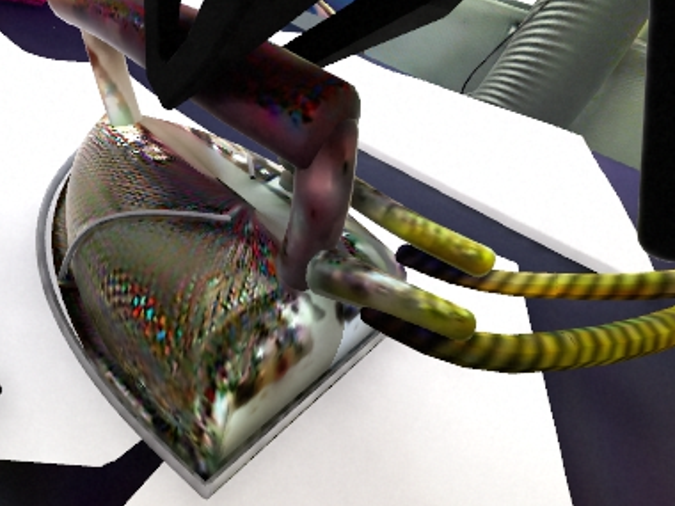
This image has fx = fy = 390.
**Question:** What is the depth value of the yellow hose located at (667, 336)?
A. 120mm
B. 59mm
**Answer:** A

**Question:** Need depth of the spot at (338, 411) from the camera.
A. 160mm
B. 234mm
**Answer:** A

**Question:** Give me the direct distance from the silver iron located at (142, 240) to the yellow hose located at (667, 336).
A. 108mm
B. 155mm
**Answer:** B

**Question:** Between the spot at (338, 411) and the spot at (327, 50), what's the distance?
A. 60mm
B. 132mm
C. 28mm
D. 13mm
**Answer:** B

